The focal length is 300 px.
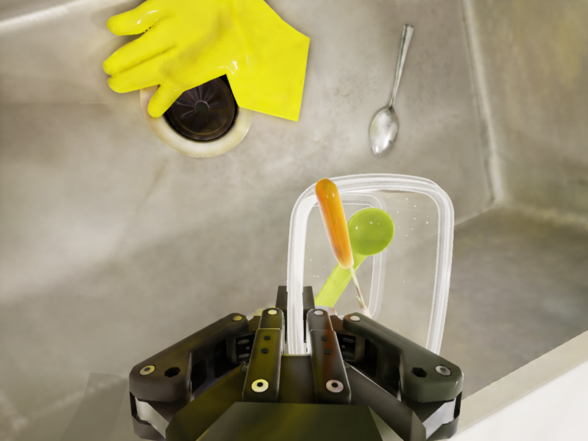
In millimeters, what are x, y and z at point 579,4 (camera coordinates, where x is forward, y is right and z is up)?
(278, 264, 200)

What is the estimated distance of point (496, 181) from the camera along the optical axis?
1.428 feet

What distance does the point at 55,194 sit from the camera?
1.055 ft

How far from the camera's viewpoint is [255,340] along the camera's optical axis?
12.8 centimetres

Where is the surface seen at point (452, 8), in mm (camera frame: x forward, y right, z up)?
(372, 197, 263)

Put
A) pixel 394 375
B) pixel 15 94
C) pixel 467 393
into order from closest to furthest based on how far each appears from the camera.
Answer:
pixel 394 375, pixel 467 393, pixel 15 94

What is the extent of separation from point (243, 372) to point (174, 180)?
279 millimetres

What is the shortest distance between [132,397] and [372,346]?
4.25 inches

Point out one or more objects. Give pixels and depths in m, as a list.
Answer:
- silver spoon [385,140]: 0.383 m
- orange utensil [341,251]: 0.191 m
- yellow rubber glove [205,52]: 0.321 m

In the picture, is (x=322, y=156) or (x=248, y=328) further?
(x=322, y=156)

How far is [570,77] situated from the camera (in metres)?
0.31

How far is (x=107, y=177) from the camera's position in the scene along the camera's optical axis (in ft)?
1.09

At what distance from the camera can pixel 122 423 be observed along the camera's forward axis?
1.022ft

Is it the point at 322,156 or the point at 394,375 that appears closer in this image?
the point at 394,375

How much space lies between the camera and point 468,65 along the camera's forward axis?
0.39 meters

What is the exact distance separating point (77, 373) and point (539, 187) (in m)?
0.62

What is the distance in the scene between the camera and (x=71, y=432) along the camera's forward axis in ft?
1.06

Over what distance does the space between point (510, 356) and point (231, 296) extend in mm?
294
